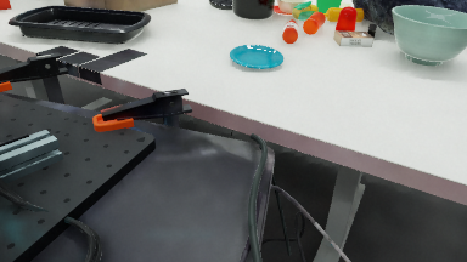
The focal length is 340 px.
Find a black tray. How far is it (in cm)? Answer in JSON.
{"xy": [112, 27], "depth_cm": 74.4}
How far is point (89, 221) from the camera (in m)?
0.29
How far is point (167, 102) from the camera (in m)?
0.41
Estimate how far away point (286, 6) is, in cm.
91.4
